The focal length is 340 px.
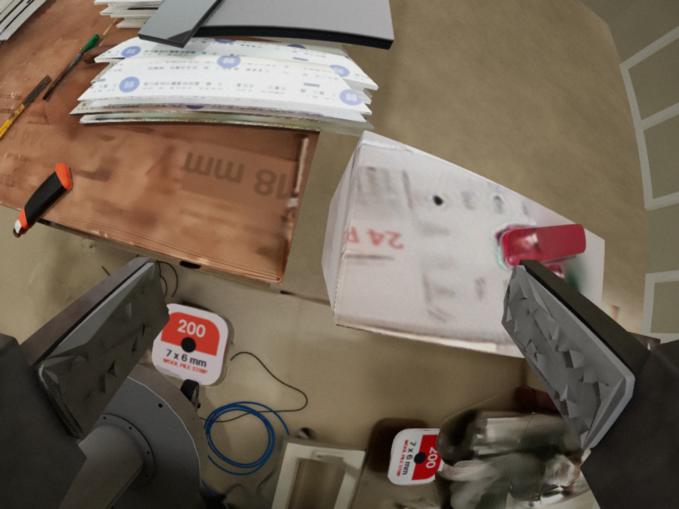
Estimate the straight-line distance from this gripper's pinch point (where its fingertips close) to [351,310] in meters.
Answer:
0.319

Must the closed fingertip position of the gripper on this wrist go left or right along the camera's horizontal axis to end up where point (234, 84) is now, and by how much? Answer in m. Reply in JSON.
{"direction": "left", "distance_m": 0.122}

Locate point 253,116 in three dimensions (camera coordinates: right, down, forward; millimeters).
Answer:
(-114, -183, 411)

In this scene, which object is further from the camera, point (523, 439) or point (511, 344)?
point (523, 439)

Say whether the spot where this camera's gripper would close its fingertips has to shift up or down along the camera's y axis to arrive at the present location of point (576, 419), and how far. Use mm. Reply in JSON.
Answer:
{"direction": "down", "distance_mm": 17}

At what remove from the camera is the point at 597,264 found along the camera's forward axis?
1.599 ft

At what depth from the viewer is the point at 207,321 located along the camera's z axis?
1101mm

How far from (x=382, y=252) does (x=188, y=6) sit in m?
0.394

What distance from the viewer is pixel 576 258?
0.469 metres

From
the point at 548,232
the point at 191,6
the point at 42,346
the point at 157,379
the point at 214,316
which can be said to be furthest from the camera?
the point at 214,316

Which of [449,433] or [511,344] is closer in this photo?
[511,344]

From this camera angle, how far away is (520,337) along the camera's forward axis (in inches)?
2.37

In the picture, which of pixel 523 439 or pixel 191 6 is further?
pixel 523 439

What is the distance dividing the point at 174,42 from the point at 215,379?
3.517 feet

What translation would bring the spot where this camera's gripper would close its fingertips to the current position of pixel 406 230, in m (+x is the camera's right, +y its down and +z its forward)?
(0.081, -0.037, 0.322)

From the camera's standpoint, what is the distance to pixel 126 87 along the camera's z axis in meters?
0.321

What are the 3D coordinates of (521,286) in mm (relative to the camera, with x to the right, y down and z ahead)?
(37, 7, 62)

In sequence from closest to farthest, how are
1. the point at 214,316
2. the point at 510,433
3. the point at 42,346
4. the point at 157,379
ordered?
the point at 42,346
the point at 157,379
the point at 214,316
the point at 510,433

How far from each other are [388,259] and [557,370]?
13.46 inches

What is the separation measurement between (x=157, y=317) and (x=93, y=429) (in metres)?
1.058

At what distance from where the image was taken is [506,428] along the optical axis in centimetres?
119.4

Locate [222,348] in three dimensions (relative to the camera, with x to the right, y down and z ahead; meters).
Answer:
(-0.411, 0.332, 1.100)

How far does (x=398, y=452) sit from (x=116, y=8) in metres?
1.543

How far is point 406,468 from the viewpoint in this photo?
3.762 ft

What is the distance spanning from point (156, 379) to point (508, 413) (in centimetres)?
137.2

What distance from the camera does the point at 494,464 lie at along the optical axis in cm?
118.8

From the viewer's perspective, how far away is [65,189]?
351mm
